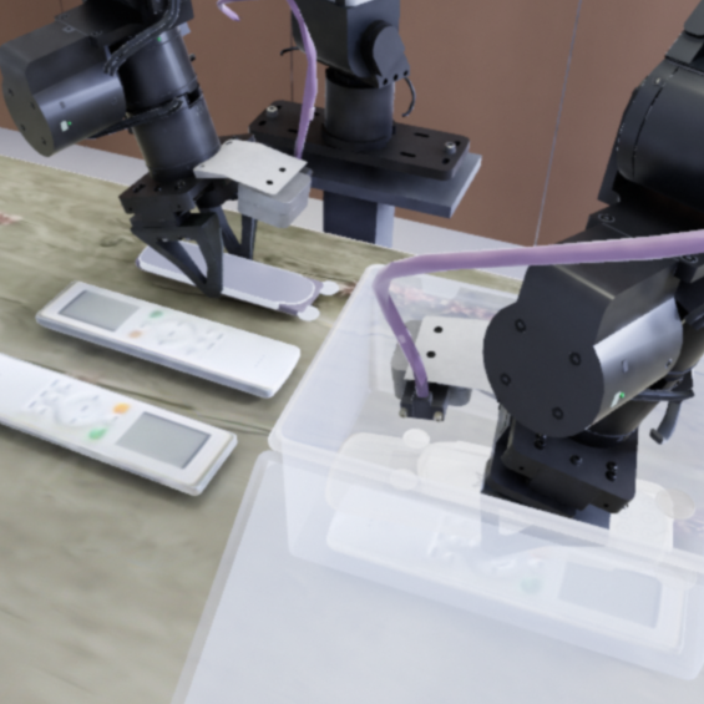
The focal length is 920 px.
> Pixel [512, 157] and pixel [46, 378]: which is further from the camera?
Pixel [512, 157]
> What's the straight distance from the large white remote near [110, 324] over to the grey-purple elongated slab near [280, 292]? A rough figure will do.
13 centimetres
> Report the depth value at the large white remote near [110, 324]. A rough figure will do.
68 centimetres
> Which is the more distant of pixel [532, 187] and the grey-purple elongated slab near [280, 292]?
Pixel [532, 187]
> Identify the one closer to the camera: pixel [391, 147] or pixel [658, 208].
Pixel [658, 208]
